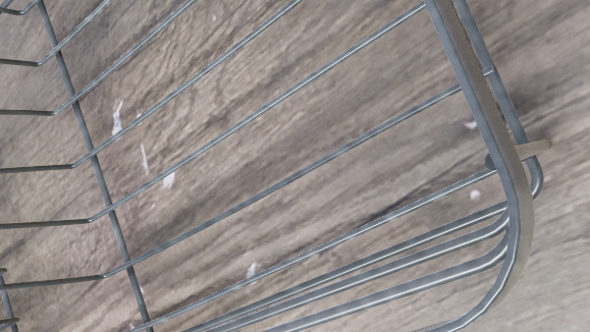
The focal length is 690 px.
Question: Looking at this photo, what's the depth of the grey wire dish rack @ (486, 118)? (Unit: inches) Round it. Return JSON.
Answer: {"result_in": 5}

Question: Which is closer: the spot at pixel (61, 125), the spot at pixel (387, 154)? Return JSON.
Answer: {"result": "spot at pixel (387, 154)"}

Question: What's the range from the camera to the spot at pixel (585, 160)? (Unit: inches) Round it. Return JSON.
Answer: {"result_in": 9}

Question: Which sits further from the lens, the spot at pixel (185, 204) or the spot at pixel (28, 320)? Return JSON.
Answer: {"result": "spot at pixel (28, 320)"}

